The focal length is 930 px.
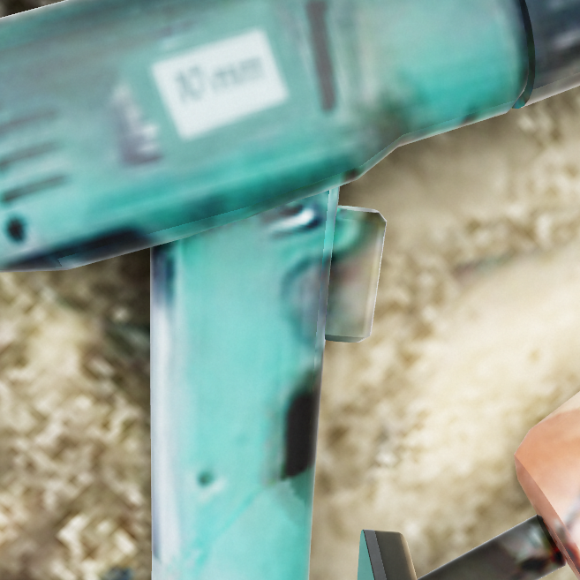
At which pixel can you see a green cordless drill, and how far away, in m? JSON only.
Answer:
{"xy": [289, 56], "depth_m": 0.189}

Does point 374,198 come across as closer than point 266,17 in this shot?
No

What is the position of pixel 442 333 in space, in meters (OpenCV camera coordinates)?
(0.042, 0.012, 0.262)

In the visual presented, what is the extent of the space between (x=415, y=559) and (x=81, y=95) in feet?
0.554

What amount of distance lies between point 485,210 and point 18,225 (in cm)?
12.8

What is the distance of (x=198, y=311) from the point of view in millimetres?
209

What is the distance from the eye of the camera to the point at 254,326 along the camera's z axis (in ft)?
0.688

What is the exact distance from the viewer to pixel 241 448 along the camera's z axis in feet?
0.704

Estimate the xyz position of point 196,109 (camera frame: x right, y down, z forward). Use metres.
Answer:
(-0.019, -0.037, 0.187)

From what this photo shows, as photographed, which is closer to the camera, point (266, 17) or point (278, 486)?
point (266, 17)

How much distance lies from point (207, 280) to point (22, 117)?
0.175 feet

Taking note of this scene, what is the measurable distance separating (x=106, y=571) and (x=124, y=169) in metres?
0.132

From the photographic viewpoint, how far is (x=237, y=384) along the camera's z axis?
0.212m

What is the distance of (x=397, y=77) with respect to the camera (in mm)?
197

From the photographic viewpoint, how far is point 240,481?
0.216 metres

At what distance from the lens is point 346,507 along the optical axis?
27.0cm

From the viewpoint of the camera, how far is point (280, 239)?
208 mm
